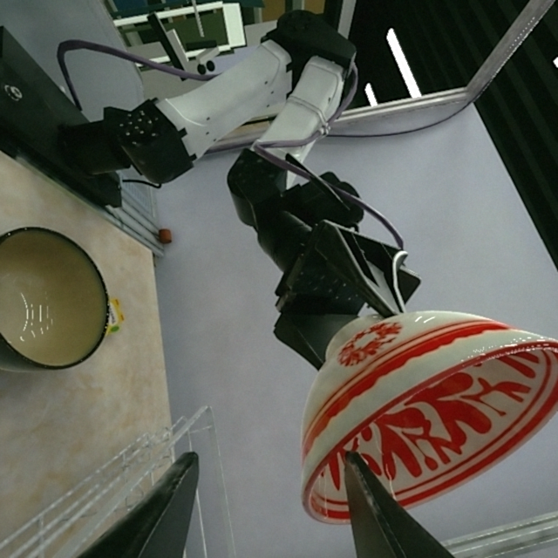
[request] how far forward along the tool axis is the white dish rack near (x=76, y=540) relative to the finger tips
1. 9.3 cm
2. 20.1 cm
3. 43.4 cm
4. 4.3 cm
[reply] 4.
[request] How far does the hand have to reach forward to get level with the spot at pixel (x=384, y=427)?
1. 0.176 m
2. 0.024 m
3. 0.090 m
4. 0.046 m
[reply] 4.
